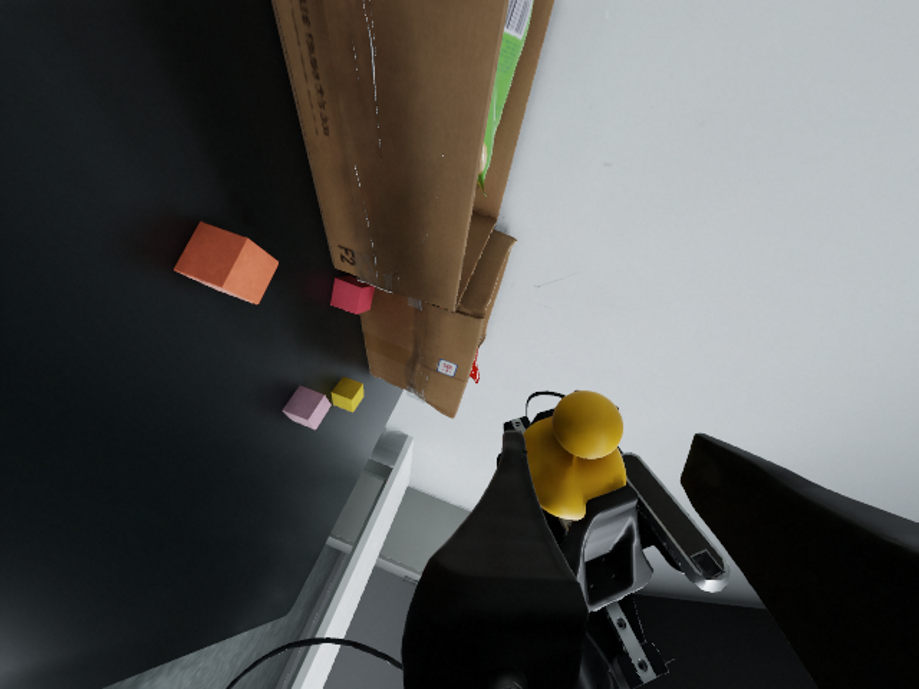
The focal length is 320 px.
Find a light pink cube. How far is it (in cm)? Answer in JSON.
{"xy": [312, 408], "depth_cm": 37.5}
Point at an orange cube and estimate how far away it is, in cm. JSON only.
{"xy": [213, 256], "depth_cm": 19.8}
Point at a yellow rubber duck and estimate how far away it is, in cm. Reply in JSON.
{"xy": [583, 421], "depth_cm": 12.5}
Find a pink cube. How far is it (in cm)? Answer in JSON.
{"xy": [346, 296], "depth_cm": 38.3}
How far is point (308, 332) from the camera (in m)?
0.366
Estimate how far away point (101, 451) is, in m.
0.194
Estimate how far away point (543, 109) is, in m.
0.369
